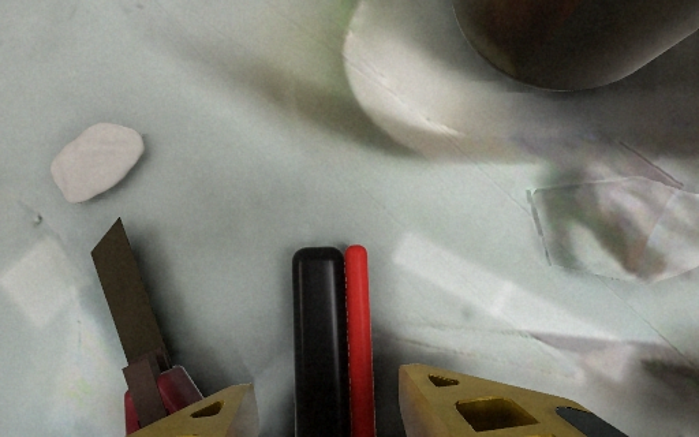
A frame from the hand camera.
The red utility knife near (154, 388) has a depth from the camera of 3 in.
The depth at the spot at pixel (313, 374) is 4 in.
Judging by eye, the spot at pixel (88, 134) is 4 in from the camera.
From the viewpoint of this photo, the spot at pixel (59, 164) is 4 in away.
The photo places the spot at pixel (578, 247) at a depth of 4 in.
